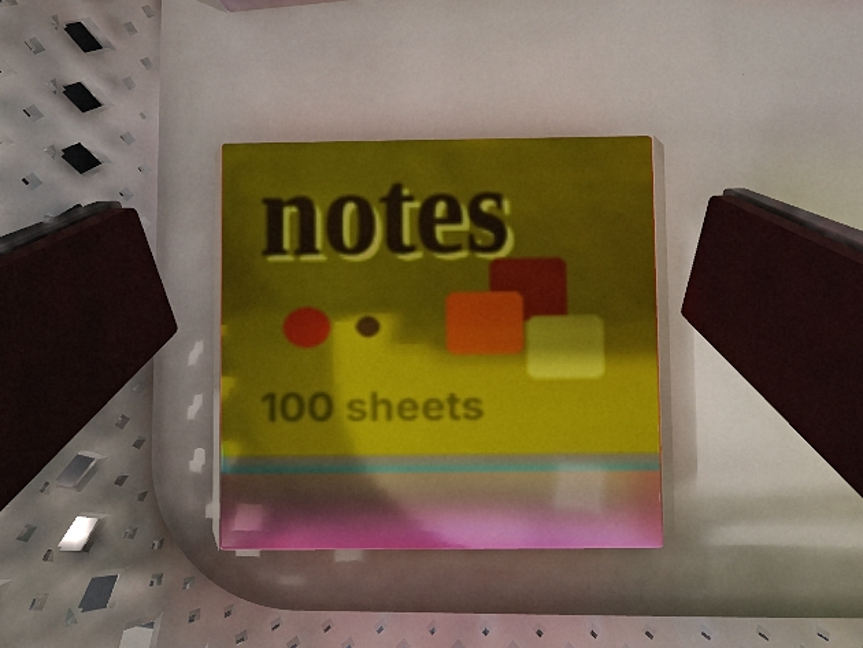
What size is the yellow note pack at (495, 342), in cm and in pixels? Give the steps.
True span ≈ 8.4 cm
Edges: (214, 344), (669, 341)
Span in pixels = √((669 − 214)² + (344 − 341)²) = 455 px
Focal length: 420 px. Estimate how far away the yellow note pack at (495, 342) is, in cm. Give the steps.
Depth = focal length × true span ÷ span in pixels = 420 × 8.4 ÷ 455 = 7.8 cm
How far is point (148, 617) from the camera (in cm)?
8.0
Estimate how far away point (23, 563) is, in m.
0.07
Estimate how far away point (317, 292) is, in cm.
7.9
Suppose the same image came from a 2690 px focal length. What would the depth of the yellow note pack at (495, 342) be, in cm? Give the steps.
Depth = focal length × true span ÷ span in pixels = 2690 × 8.4 ÷ 455 = 49.7 cm
